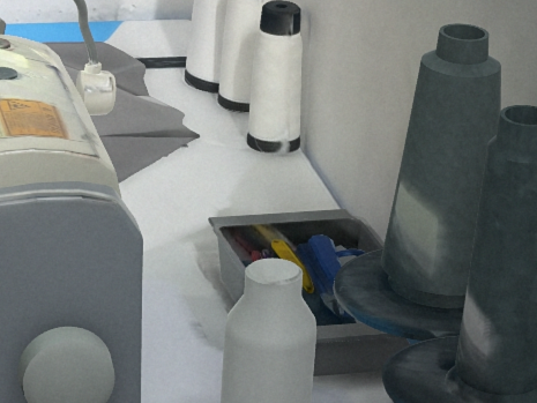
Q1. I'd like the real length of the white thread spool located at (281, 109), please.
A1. 0.14 metres

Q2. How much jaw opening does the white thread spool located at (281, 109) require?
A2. 0.04 metres

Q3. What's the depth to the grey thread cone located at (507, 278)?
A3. 1.34 metres

